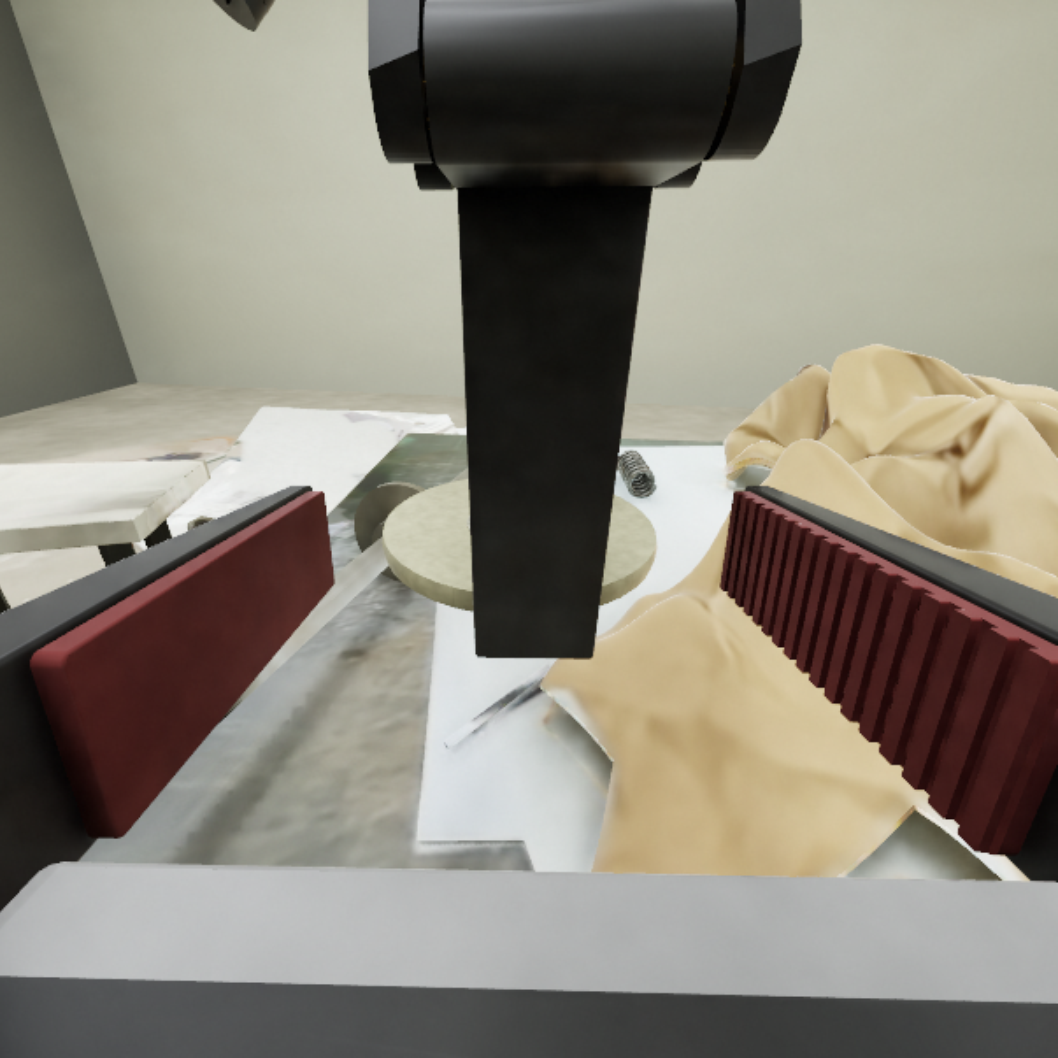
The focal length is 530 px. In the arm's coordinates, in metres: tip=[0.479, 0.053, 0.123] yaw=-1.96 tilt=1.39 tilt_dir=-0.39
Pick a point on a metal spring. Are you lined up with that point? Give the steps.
Metal spring: at (629, 465)
Where the gripper would land if it went straight down: (519, 844)
Offset right in the picture ~ 0.097 m
Offset up in the picture ~ 0.324 m
Picture right, in the arm's axes = (cos(yaw), sin(yaw)) = (cos(-1.96), sin(-1.96)) = (-0.379, -0.925)
Picture up, in the arm's axes = (-sin(yaw), cos(yaw)) = (0.925, -0.379)
Move = offset right * picture right + offset up * picture up = 0.097 * (-0.379, -0.925) + 0.324 * (0.925, -0.379) = (0.263, -0.213) m
Goal = tip + move = (0.479, 0.053) + (0.263, -0.213) = (0.742, -0.160) m
Length of the move = sqrt(0.263**2 + (-0.213)**2) = 0.338 m
Lined up (within 0.02 m)? 0.338 >= 0.02, so no
